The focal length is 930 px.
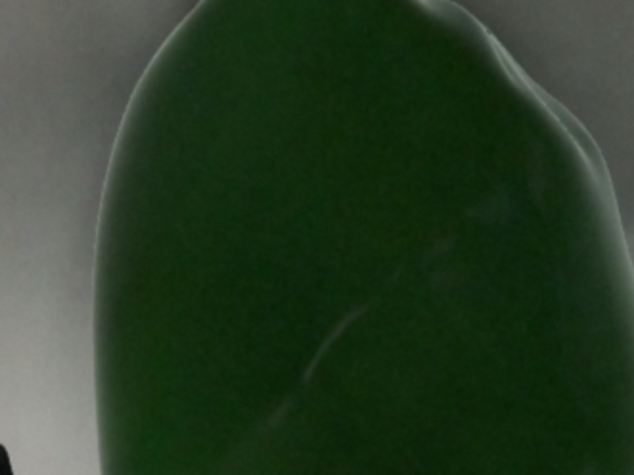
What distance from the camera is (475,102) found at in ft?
0.319

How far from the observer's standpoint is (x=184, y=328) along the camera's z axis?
10.1 centimetres

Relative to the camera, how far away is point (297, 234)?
0.094m

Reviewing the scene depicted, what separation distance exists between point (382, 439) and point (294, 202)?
2.7 cm

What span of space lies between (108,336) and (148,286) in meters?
0.011

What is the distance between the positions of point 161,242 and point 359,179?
0.024m

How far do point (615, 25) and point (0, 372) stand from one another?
12.7 cm

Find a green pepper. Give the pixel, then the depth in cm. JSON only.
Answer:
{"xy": [317, 454], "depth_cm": 9.8}

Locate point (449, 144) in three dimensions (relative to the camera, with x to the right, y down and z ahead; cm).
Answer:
(1.4, -1.0, 9.6)

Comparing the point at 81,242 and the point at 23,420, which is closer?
the point at 81,242

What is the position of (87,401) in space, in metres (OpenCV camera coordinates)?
(-0.046, 0.033, 0.185)

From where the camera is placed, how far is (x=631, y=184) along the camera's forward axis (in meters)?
0.168

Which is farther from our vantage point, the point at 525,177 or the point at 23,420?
the point at 23,420

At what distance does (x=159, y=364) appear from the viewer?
103 millimetres

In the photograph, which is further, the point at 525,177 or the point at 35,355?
the point at 35,355

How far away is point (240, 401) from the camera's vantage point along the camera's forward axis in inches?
3.80

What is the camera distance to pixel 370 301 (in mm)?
91

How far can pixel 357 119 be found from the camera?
0.324 ft
